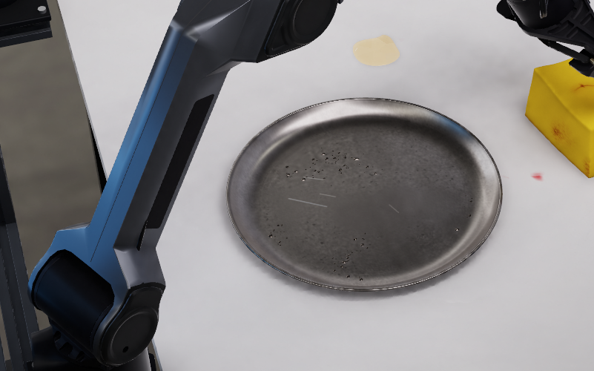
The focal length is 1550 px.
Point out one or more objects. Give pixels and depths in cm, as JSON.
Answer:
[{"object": "plate", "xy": [314, 177], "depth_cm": 152.3}]

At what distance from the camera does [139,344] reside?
121.4 cm

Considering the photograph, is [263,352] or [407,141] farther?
[407,141]

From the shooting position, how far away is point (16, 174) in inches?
103.94

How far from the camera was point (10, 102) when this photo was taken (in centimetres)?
277.5

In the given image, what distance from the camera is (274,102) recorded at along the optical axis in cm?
160.8

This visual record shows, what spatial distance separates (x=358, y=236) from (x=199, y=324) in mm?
179

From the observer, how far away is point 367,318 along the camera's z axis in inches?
54.77

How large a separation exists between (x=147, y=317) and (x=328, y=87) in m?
0.49

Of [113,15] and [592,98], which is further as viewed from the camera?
[113,15]

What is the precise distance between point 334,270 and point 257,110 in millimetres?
241

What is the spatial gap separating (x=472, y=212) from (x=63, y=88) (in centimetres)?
145.8

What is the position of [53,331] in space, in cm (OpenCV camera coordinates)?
(-19.5, 11.7, 124.0)

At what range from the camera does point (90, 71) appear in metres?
1.66

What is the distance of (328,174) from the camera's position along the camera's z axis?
5.003ft

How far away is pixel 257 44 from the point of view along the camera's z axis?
3.749 feet

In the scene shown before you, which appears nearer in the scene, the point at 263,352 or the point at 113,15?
the point at 263,352

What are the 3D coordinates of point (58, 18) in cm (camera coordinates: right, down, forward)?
(-45.3, -31.7, 294.7)
